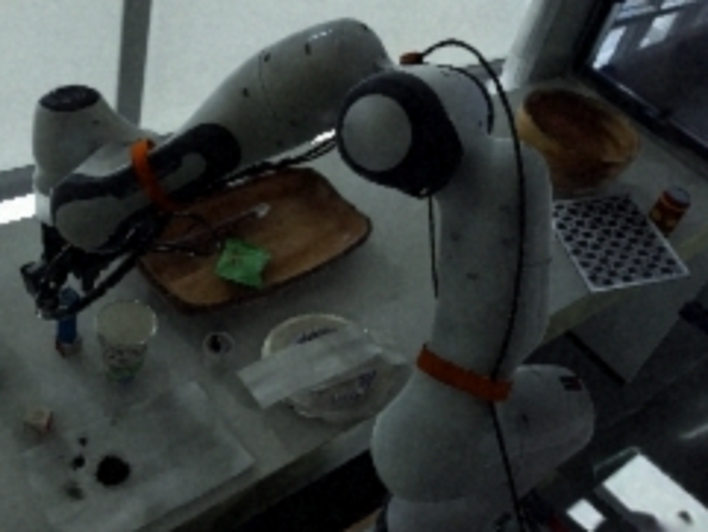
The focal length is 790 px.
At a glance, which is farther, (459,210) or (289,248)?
(289,248)

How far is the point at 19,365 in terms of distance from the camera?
3.919 feet

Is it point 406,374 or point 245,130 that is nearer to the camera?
point 245,130

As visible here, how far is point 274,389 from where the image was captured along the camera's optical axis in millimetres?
1229

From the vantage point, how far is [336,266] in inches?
60.01

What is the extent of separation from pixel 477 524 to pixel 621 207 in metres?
1.17

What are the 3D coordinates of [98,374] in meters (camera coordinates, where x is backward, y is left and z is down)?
(-1.218, 0.391, 0.165)

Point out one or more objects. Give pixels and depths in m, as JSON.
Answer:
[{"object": "calibration board", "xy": [624, 257], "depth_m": 1.733}, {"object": "wooden bowl", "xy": [583, 139], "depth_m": 2.006}, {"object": "patterned paper cup", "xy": [130, 321], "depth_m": 1.211}, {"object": "stained white paper towel", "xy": [189, 436], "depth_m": 1.179}, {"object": "white paper strip", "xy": [262, 386], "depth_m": 1.232}]

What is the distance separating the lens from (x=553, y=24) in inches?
84.58

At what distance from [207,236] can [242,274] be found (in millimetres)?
110

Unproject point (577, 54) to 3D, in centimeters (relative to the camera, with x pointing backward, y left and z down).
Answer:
(-229.4, -65.5, -62.2)

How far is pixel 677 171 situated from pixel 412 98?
165.7 centimetres

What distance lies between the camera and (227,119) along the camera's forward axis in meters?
0.81

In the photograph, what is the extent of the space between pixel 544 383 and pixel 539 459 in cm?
7.7

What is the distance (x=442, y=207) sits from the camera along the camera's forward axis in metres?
0.75

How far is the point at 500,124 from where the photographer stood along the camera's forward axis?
206.8 cm

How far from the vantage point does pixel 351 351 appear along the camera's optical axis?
1.32 m

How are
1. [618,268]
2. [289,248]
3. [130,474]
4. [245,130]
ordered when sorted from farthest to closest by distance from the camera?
[618,268] → [289,248] → [130,474] → [245,130]
